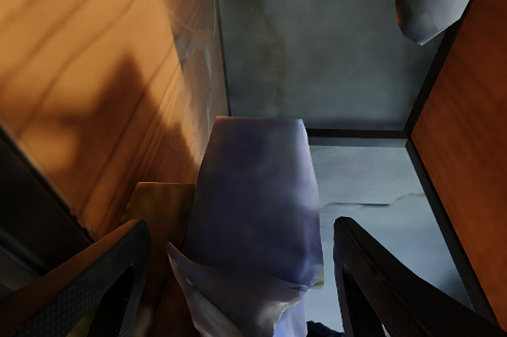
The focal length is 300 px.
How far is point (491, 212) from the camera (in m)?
0.291
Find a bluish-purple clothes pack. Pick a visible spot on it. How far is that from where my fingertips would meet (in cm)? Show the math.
Where the fingertips would meet: pixel (241, 231), depth ~ 10.2 cm
Bluish-purple clothes pack: pixel (229, 301), depth ~ 6.2 cm
Forward = object depth - fingertip depth = 6.2 - 10.2 = -4.0 cm
Right of the fingertips ~ 0.0 cm
Down from the fingertips ~ 0.6 cm
Distance = sqrt(forward**2 + right**2 + down**2) = sqrt((-4.0)**2 + 0.0**2 + 0.6**2) = 4.0 cm
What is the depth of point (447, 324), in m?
0.050
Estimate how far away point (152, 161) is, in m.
0.168
